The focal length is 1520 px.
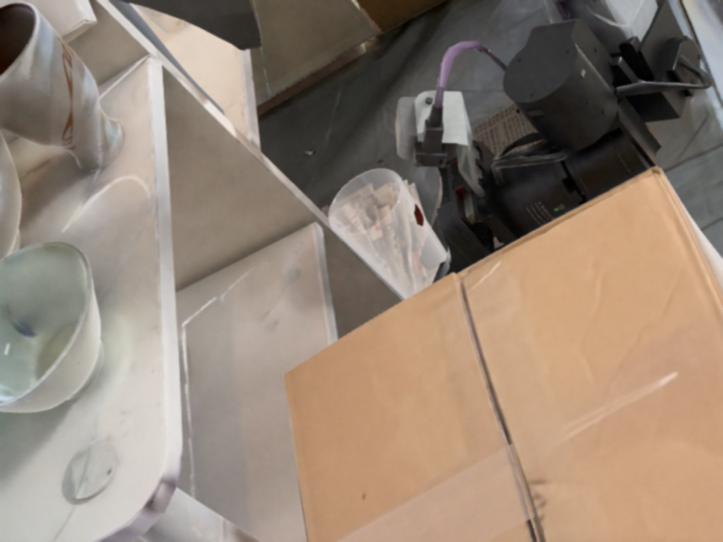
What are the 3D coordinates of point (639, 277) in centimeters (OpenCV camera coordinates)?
(14.1, 0.3, 76.7)

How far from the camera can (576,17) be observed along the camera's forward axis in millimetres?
1052

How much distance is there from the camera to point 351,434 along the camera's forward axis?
82.5 cm

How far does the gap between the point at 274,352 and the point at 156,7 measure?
408 millimetres

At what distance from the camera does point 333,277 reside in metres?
1.241

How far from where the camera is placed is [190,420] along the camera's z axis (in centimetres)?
113.7

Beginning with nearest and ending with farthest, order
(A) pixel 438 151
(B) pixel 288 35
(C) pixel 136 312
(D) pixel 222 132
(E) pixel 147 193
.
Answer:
1. (C) pixel 136 312
2. (E) pixel 147 193
3. (A) pixel 438 151
4. (D) pixel 222 132
5. (B) pixel 288 35

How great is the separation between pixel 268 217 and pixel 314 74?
1.566 ft

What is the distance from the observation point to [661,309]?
0.748m

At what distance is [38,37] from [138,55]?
0.123m

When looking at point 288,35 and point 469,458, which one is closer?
point 469,458

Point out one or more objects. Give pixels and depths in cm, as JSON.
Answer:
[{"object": "clear slim glass", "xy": [368, 214], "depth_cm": 114.0}]

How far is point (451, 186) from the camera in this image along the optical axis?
107.2cm

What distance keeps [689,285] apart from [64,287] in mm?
380

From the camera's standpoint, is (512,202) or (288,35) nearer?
(512,202)

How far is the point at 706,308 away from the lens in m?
0.732

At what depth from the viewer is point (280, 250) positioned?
3.889ft

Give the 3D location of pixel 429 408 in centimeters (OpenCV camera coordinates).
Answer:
(3.6, 7.3, 79.8)
